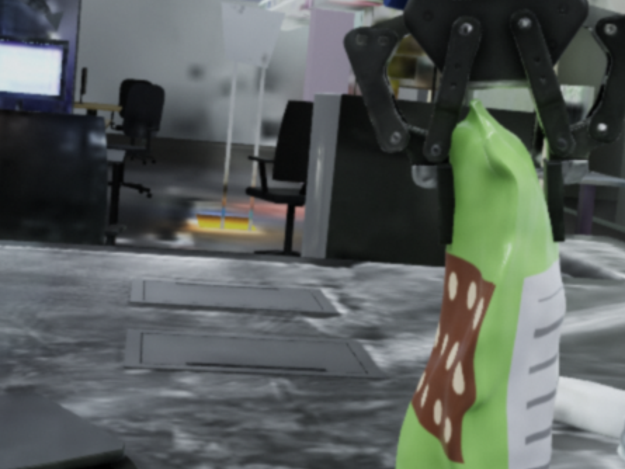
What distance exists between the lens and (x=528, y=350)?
474 mm

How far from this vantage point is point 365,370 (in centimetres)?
98.3

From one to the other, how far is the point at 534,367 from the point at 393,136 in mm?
121

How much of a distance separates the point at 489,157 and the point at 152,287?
872 mm

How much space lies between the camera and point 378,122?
1.643 ft

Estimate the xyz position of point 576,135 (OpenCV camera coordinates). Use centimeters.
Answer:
(12.0, -4.5, 49.3)

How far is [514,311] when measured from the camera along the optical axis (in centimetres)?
46.0

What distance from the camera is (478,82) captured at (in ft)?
1.623

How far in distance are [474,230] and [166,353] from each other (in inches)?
21.72

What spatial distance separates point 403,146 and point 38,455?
0.286m

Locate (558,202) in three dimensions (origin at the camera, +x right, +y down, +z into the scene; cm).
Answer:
(11.2, -1.4, 49.7)

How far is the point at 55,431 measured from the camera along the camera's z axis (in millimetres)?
672

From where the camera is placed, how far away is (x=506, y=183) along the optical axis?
17.40 inches

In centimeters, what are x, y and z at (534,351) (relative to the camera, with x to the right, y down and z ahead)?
(9.7, 5.1, 48.0)

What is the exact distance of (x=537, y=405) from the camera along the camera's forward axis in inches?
19.19

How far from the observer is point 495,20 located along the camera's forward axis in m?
0.488

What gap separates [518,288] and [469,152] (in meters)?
0.062

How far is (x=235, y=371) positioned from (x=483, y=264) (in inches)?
20.00
